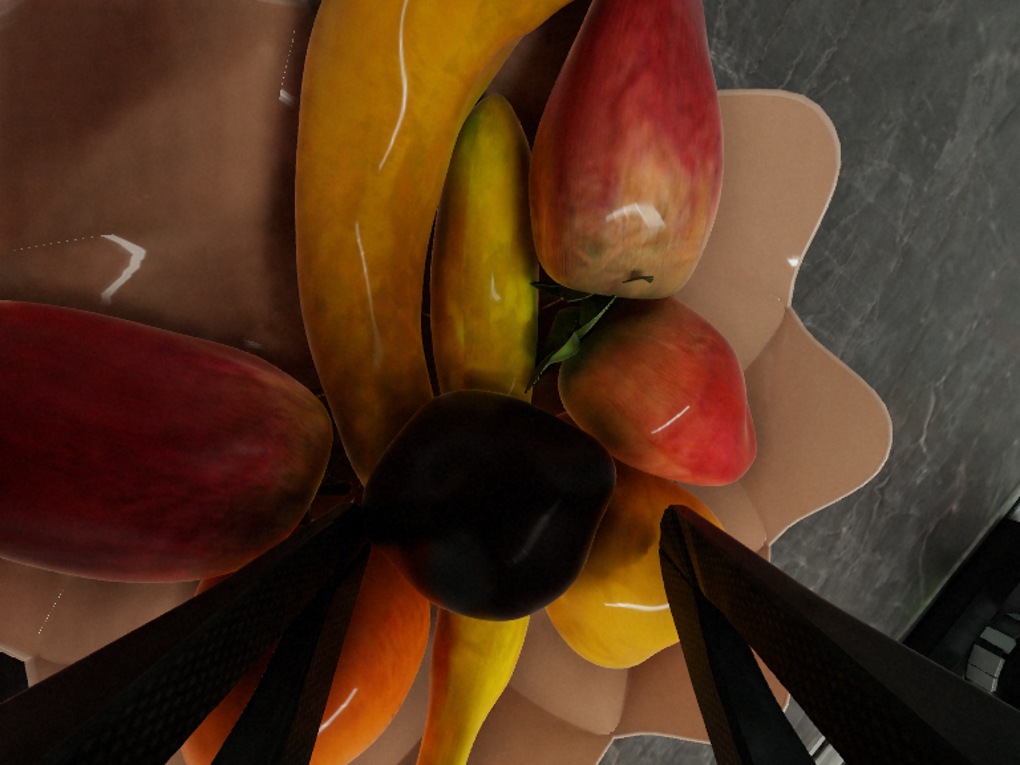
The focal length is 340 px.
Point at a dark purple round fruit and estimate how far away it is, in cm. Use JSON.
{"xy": [476, 542], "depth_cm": 7.0}
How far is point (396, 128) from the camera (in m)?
0.07
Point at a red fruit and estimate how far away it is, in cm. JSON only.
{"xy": [656, 424], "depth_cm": 8.8}
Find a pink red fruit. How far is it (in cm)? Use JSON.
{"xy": [644, 160], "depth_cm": 7.2}
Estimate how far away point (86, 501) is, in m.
0.06
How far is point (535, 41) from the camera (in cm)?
9.1
